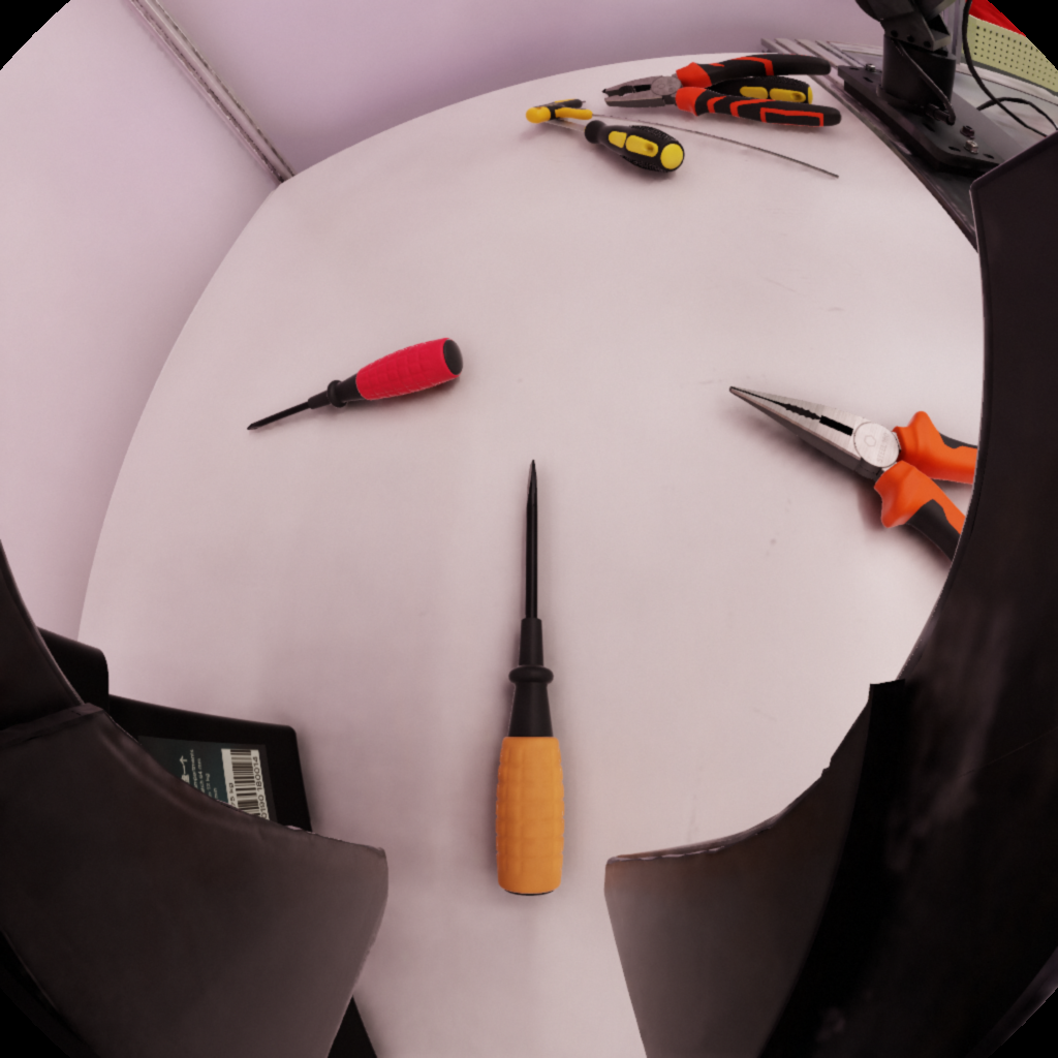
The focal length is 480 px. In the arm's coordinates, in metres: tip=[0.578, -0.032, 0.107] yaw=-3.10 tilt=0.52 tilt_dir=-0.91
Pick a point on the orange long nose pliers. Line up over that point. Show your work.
Orange long nose pliers: at (909, 499)
Spot straight below the gripper: (575, 792)
Error right in the picture ~ 0.125 m
Error up in the picture ~ 0.087 m
Picture right, in the arm's axes = (cos(yaw), sin(yaw)) = (cos(-3.10), sin(-3.10)) = (-0.999, -0.042)
Picture up, in the arm's axes = (-sin(yaw), cos(yaw)) = (0.042, -0.999)
Move = error right * picture right + error up * picture up = 0.125 * (-0.999, -0.042) + 0.087 * (0.042, -0.999) = (-0.121, -0.092) m
Goal = tip + move = (0.578, -0.032) + (-0.121, -0.092) = (0.457, -0.124) m
Length of the move = sqrt((-0.121)**2 + (-0.092)**2) = 0.152 m
Lined up to begin with (within 0.02 m)? 0.152 >= 0.02, so no
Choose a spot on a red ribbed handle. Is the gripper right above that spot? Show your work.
Red ribbed handle: at (402, 375)
Spot straight below the gripper: (575, 792)
Error right in the picture ~ -0.077 m
Error up in the picture ~ 0.180 m
Picture right, in the arm's axes = (cos(yaw), sin(yaw)) = (cos(-3.10), sin(-3.10)) = (-0.999, -0.042)
Picture up, in the arm's axes = (-sin(yaw), cos(yaw)) = (0.042, -0.999)
Move = error right * picture right + error up * picture up = -0.077 * (-0.999, -0.042) + 0.180 * (0.042, -0.999) = (0.084, -0.177) m
Goal = tip + move = (0.578, -0.032) + (0.084, -0.177) = (0.662, -0.209) m
Length of the move = sqrt(0.084**2 + (-0.177)**2) = 0.196 m
Lined up (within 0.02 m)? 0.196 >= 0.02, so no
